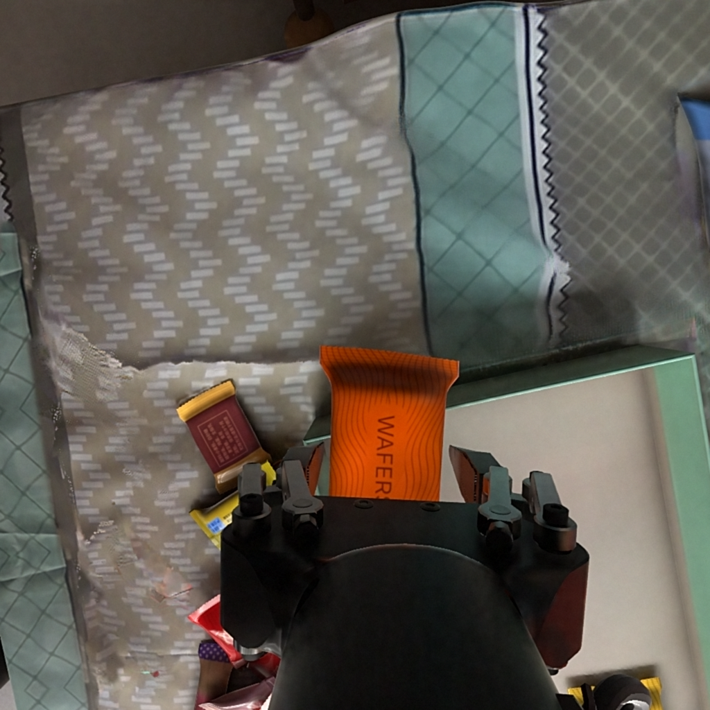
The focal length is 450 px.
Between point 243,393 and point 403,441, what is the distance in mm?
145

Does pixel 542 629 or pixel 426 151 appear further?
pixel 426 151

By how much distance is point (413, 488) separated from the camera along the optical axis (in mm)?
212

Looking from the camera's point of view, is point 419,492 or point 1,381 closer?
point 419,492

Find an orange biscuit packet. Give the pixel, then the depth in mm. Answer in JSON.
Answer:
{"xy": [401, 410], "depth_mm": 208}

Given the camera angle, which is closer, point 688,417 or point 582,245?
point 688,417

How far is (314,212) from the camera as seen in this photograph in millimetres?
304

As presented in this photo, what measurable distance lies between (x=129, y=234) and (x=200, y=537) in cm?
22.1

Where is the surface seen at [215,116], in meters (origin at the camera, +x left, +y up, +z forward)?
(0.093, 0.159, 0.300)

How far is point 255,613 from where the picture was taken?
103mm

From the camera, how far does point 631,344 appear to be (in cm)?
29.5

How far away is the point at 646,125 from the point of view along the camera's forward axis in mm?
289

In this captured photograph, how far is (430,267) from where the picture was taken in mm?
298

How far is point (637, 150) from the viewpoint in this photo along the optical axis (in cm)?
29.0

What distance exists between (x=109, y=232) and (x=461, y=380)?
0.26m

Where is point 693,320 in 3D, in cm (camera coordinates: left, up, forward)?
(-22.1, 2.2, 29.3)

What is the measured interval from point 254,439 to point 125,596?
16.2 centimetres

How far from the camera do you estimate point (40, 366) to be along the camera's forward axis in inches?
12.61
